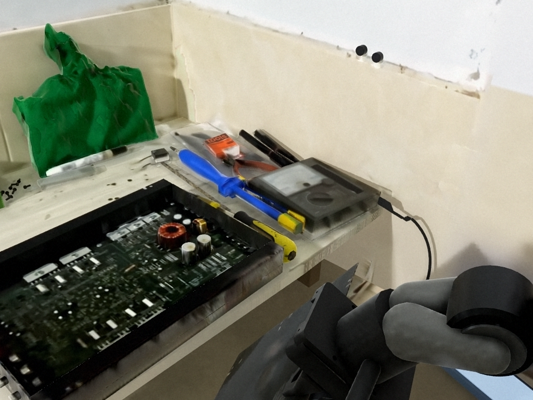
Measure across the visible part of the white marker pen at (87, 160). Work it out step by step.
Physical size ≈ 14.8 cm
Endpoints: (46, 173), (128, 148)
Apparent size = √((128 − 46)² + (173 − 148)²) = 86 px
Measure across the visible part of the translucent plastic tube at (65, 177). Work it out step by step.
Physical size ≈ 9.4 cm
Endpoints: (38, 185), (95, 169)
Apparent size = √((95 − 38)² + (185 − 169)²) = 59 px
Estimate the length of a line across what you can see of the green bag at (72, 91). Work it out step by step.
Physical size ≈ 23.2 cm
Endpoints: (13, 112), (138, 68)
Apparent size = √((138 − 13)² + (112 − 68)²) = 133 px
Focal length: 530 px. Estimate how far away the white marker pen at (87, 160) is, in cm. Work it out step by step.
Depth = focal length × physical size ÷ apparent size = 530 × 14.8 ÷ 86 = 91.2 cm
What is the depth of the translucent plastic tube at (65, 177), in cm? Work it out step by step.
Depth = focal length × physical size ÷ apparent size = 530 × 9.4 ÷ 59 = 84.4 cm
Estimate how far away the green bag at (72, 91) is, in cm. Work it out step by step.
Depth = focal length × physical size ÷ apparent size = 530 × 23.2 ÷ 133 = 92.5 cm
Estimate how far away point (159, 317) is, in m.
0.571
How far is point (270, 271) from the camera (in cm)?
68.0
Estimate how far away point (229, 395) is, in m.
0.619
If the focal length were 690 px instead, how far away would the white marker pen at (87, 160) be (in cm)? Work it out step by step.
Depth = focal length × physical size ÷ apparent size = 690 × 14.8 ÷ 86 = 118.7 cm
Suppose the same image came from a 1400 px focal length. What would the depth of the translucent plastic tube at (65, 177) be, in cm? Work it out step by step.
Depth = focal length × physical size ÷ apparent size = 1400 × 9.4 ÷ 59 = 223.1 cm
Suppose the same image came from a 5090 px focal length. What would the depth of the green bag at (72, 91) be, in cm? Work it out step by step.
Depth = focal length × physical size ÷ apparent size = 5090 × 23.2 ÷ 133 = 887.9 cm
